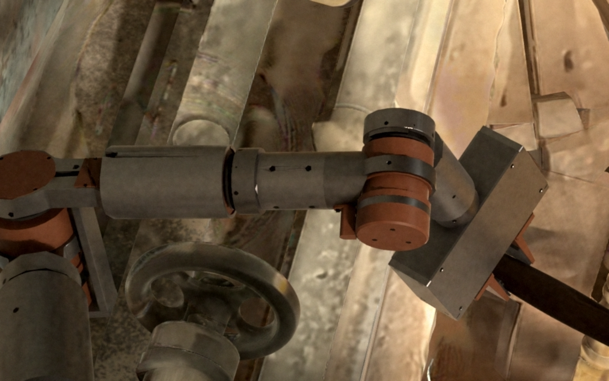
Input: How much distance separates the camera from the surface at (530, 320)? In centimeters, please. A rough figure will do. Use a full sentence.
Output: Measured from the camera, the surface at (530, 320) is 254 cm away.
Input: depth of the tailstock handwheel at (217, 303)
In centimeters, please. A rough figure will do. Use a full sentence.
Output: The camera sees the tailstock handwheel at (217, 303) at a depth of 172 cm.
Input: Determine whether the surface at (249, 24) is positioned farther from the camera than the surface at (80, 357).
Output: yes
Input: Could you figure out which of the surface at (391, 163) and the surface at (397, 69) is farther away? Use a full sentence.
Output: When the surface at (391, 163) and the surface at (397, 69) are compared by camera distance, the farther is the surface at (397, 69).
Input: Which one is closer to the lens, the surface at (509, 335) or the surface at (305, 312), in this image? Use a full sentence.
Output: Of the surface at (509, 335) and the surface at (305, 312), the camera is closer to the surface at (305, 312).
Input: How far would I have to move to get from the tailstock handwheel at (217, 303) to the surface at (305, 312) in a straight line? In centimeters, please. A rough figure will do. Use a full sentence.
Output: The estimated distance from the surface at (305, 312) to the tailstock handwheel at (217, 303) is 22 cm.
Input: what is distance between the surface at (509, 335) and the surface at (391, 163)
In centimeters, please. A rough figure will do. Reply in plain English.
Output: Straight-line distance, the surface at (509, 335) to the surface at (391, 163): 110 cm.
